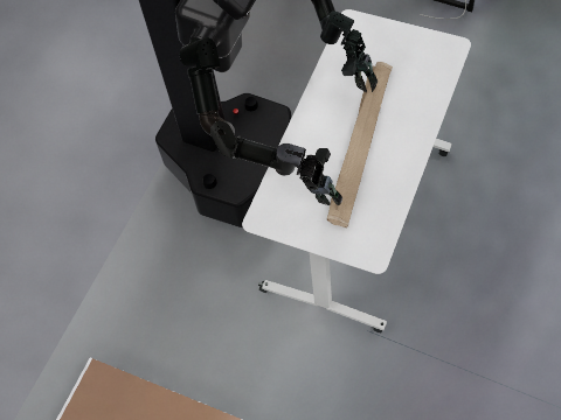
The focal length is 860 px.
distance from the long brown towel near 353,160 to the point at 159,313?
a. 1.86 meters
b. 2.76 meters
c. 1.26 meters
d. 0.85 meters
c
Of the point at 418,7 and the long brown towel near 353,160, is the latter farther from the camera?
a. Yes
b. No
b
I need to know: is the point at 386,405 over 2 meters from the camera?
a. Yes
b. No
a
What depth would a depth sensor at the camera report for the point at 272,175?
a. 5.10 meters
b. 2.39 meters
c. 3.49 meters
c
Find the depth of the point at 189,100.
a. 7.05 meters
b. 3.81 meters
b
